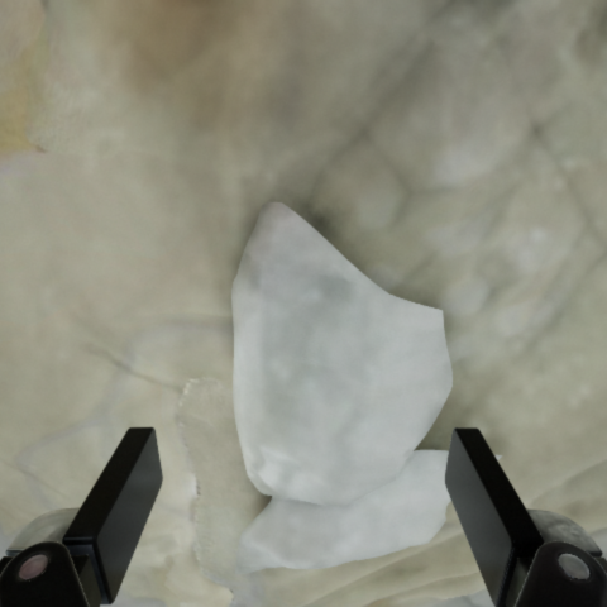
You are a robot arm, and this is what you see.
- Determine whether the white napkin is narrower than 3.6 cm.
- Nope.
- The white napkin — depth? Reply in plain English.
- In camera coordinates, the white napkin has a depth of 14.9 cm.
